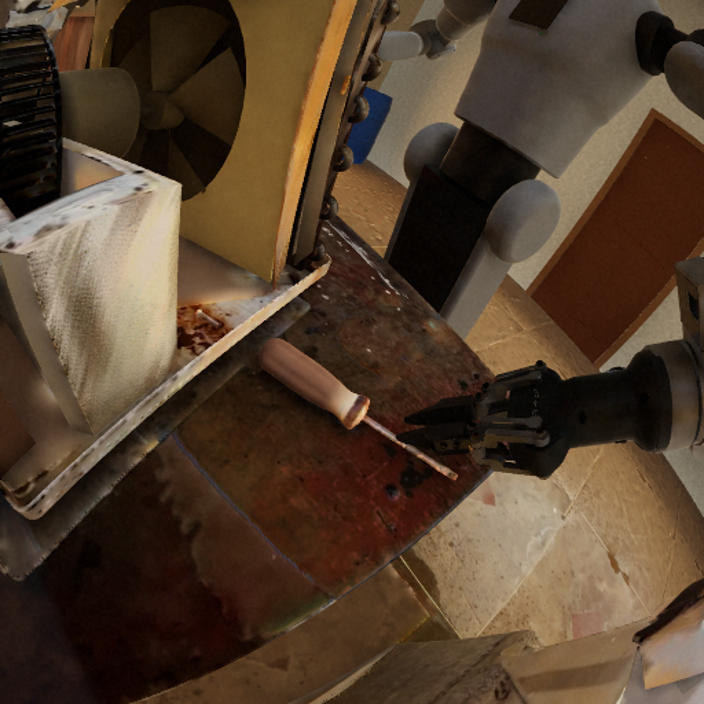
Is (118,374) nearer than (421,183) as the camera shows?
Yes

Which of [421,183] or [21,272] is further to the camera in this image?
[421,183]

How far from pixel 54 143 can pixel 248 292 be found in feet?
0.666

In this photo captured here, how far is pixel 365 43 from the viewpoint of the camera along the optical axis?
0.672 feet

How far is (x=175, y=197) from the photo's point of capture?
140 millimetres

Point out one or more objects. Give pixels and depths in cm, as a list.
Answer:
- long screwdriver (336,396): 29.2 cm

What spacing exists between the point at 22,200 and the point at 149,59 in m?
0.238

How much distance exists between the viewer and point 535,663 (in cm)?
33.8

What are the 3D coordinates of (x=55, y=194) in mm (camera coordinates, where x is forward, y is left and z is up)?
(156, 185, 99)

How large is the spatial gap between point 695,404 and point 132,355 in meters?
0.324

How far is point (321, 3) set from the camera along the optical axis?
0.494 ft

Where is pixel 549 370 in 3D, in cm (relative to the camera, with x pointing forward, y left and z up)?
(24.7, -15.1, -1.4)

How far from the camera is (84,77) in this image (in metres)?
0.154

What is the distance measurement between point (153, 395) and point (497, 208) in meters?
0.474

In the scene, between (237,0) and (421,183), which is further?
(421,183)

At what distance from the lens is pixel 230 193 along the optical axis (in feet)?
0.886

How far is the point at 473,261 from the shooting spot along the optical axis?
1.741 ft

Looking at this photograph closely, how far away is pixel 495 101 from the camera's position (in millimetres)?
398
